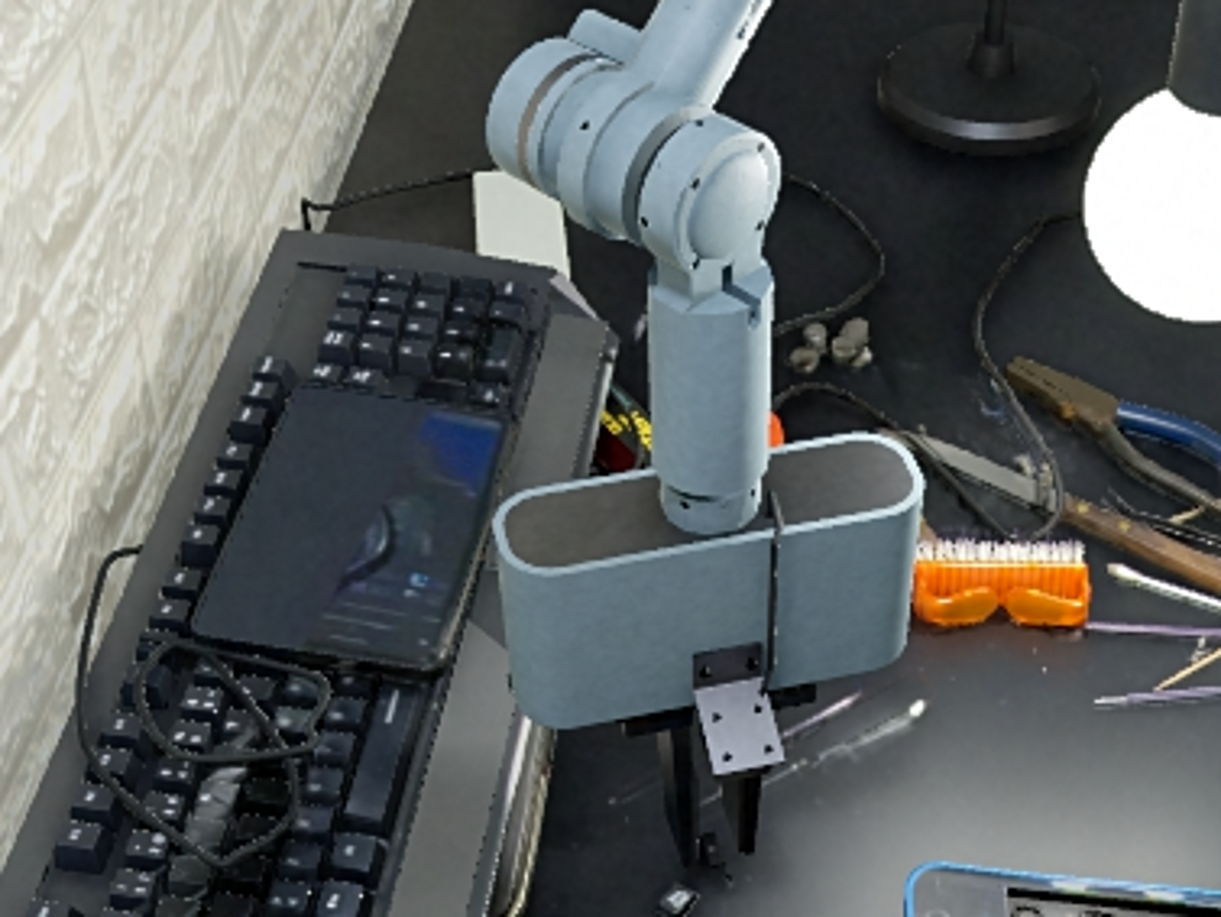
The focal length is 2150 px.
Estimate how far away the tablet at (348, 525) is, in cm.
97.8
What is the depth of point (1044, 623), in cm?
102.1
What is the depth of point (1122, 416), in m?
1.118
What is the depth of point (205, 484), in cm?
96.1
